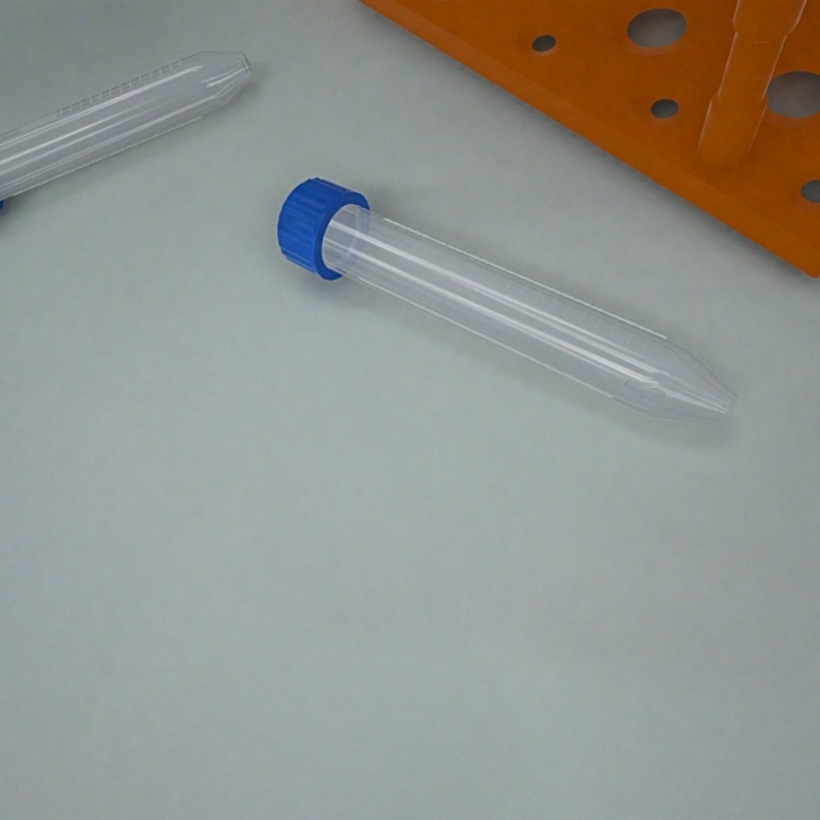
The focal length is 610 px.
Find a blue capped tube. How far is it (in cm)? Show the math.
Pixel: (630, 376)
Opposite edges: (328, 223), (730, 411)
Apparent size = sqrt((730 - 328)^2 + (411 - 223)^2) = 444 px
Physical size: about 9.0 cm
Distance = focal length * physical size / apparent size = 610 * 9.0 / 444 = 12.4 cm
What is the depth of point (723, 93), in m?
0.116
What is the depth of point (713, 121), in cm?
12.0
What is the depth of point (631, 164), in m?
0.144
